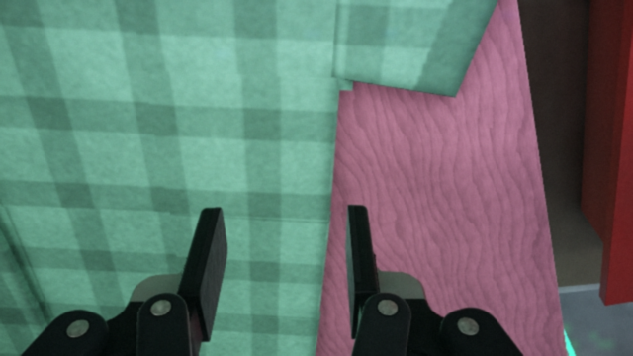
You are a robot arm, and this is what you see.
> How distant is the spot at <328, 81> from the gripper fingertips?
approximately 5.5 cm
> Looking at the gripper, is the spot at <197, 165> off to its left or its right?
left
> Before grasping the spot at <50, 89>, should you move the gripper right?
nope
